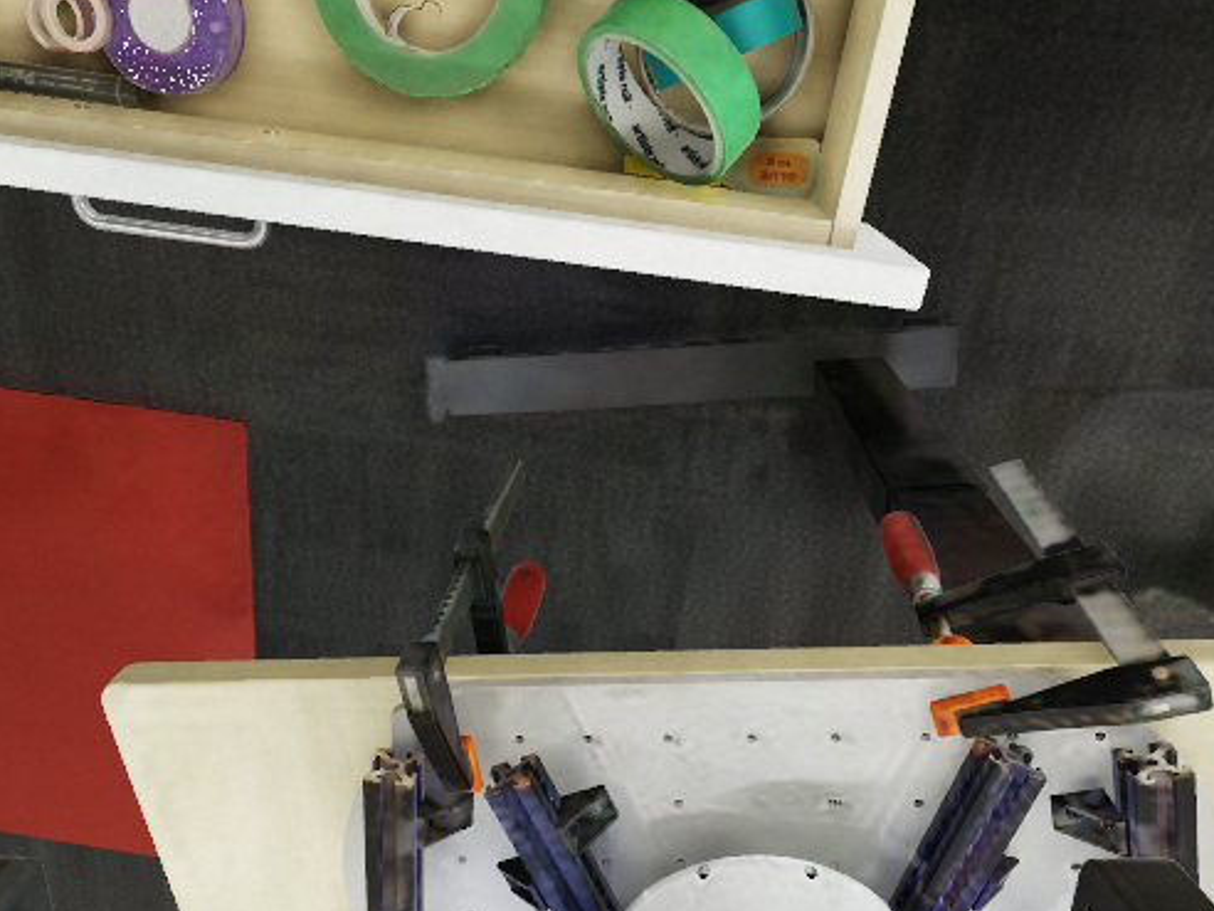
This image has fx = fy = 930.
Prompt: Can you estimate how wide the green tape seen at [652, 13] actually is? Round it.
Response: 9 cm

